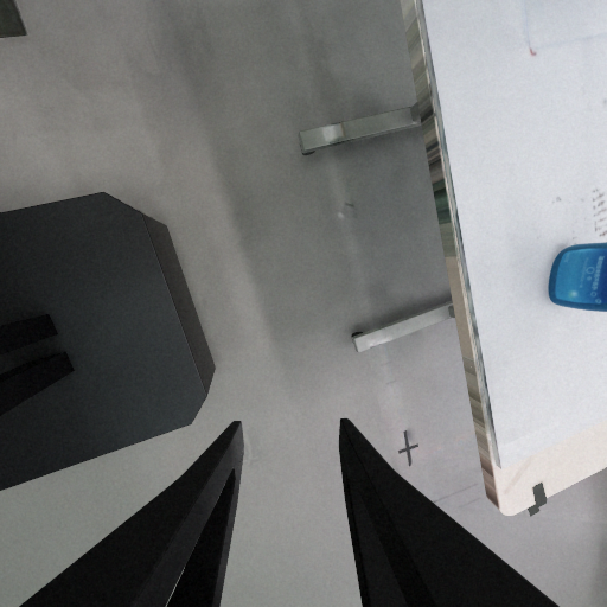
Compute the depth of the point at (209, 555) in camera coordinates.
Somewhere near 74 mm.

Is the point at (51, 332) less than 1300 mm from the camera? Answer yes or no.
Yes

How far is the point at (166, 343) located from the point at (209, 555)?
That's roughly 692 mm.

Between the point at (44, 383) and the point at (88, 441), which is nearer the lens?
It's the point at (44, 383).

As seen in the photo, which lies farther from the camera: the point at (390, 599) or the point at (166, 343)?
The point at (166, 343) is further away.

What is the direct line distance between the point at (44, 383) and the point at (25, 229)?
Approximately 336 mm.

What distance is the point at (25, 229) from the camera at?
595 mm, roughly.

